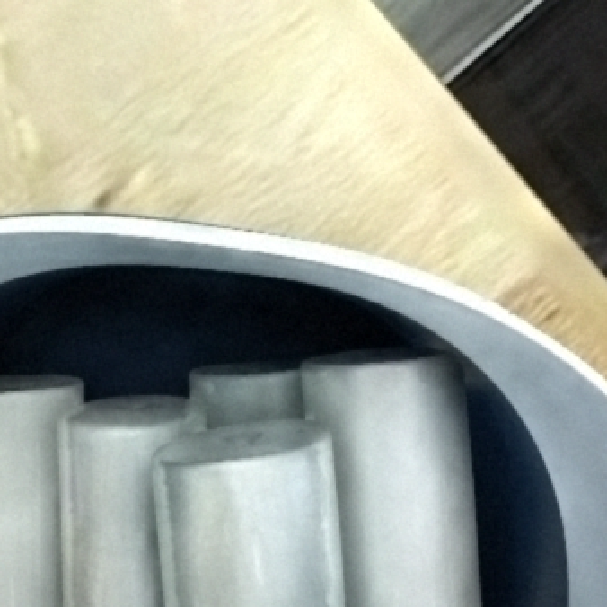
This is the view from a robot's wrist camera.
(1) How far do you reckon pixel 606,223 is from pixel 528,158?
[a] 15 centimeters [b] 10 centimeters
Solution: a
(2) I want to know how far pixel 223,370 is from pixel 126,9.
[a] 4 centimeters [b] 6 centimeters [c] 9 centimeters
Solution: c
(3) Does the camera see pixel 126,9 at a greater distance than pixel 158,241?
[a] No [b] Yes
Solution: b
(4) How much distance lies between pixel 369,369 and pixel 158,241, point to point?
[a] 3 centimeters [b] 7 centimeters
Solution: b
(5) Say the depth of pixel 369,369.
[a] 8 centimeters [b] 13 centimeters
Solution: b
(6) Please identify which of pixel 223,370 and pixel 606,223 is nearest the camera.
[a] pixel 606,223 [b] pixel 223,370
Solution: b
